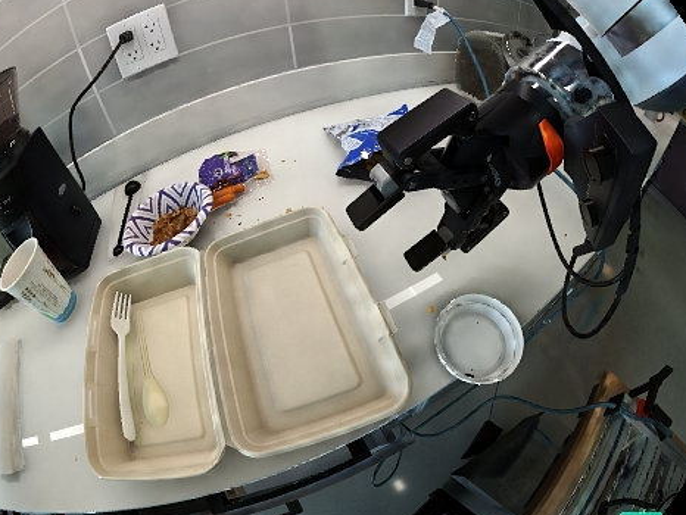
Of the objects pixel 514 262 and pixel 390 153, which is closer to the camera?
pixel 390 153

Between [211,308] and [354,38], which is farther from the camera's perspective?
[354,38]

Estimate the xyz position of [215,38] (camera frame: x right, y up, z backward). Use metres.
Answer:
(-0.236, 0.412, -0.401)

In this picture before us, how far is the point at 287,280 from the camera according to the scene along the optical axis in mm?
296

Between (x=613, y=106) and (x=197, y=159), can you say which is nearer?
(x=613, y=106)

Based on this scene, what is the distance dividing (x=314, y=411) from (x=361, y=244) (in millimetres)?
197

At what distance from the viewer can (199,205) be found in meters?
0.382

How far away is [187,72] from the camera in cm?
42.2

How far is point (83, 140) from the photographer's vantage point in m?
0.383

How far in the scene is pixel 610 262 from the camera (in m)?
1.296

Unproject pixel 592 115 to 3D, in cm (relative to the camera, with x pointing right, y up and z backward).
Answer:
(14.0, 7.8, -10.6)

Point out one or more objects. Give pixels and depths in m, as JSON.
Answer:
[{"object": "snacks", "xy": [165, 218], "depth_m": 0.377}, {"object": "cream plastic spoon", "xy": [155, 400], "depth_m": 0.220}, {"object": "folded paper towel", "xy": [15, 346], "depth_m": 0.241}, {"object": "beige takeaway container", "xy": [271, 350], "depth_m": 0.250}, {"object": "black coffee grinder", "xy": [16, 193], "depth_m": 0.200}, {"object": "white round lid", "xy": [492, 346], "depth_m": 0.253}]

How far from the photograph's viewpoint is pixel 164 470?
0.160 m

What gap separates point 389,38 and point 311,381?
0.723 metres

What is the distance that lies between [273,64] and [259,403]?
59.7 centimetres

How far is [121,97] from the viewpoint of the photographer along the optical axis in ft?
1.246

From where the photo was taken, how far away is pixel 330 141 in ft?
1.644

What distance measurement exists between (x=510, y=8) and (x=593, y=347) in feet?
4.858
